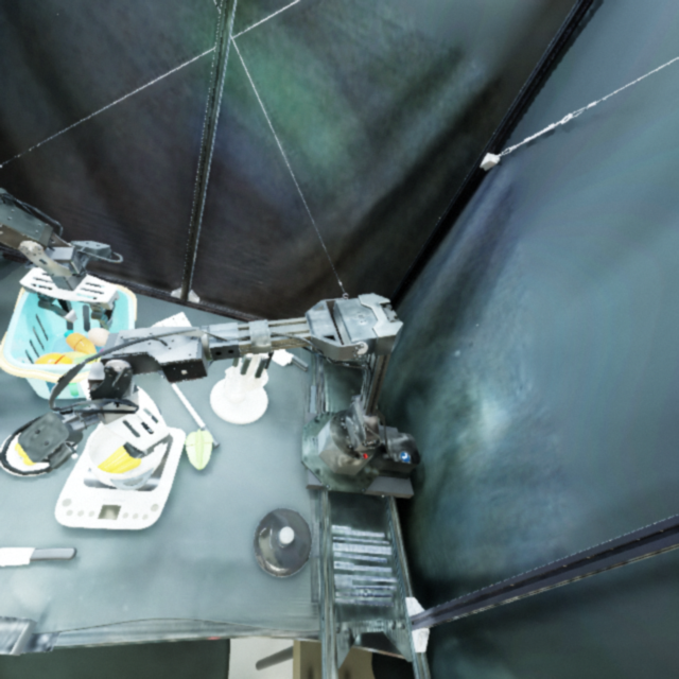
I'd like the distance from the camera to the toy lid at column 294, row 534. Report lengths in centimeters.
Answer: 60.8
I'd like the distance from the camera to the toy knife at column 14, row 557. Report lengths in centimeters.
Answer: 44.8
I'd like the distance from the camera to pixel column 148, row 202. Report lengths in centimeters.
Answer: 77.1
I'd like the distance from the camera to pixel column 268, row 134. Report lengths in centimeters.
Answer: 70.0
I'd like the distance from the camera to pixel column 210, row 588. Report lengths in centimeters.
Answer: 51.6
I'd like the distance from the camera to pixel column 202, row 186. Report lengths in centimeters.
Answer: 73.5
